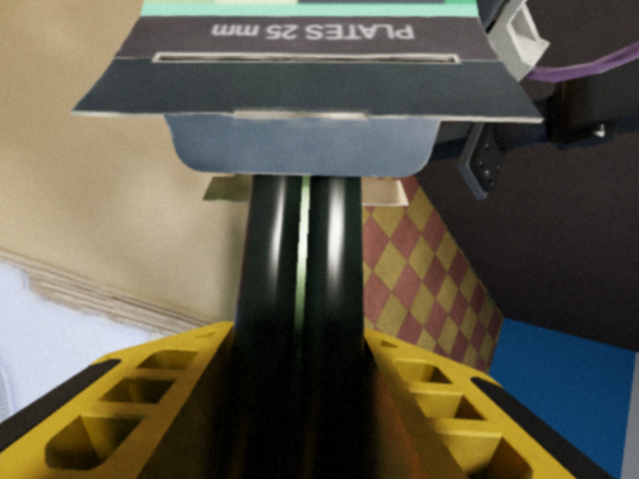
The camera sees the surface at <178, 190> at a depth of 333 millimetres.
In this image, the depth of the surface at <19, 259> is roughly 248 millimetres.
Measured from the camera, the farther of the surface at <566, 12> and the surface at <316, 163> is the surface at <566, 12>.
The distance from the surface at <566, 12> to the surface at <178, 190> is 1398 millimetres.
